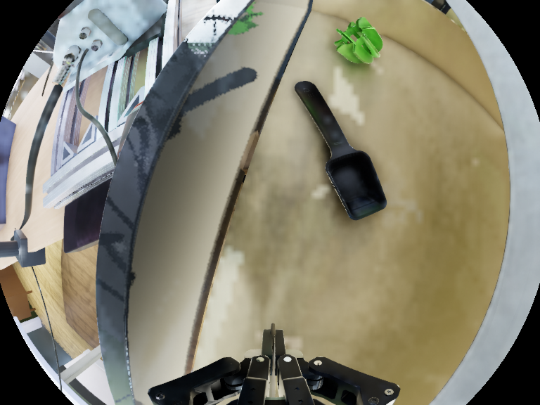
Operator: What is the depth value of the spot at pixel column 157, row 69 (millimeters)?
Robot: Approximately 164 mm.
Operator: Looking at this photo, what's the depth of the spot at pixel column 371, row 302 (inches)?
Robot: Roughly 6.7 in.
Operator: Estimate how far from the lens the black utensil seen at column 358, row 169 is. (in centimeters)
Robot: Looks like 17.3 cm.
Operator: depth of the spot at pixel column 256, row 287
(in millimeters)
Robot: 173 mm.
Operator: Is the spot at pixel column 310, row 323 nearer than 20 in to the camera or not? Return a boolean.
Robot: True
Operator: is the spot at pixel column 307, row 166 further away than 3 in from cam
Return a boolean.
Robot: True
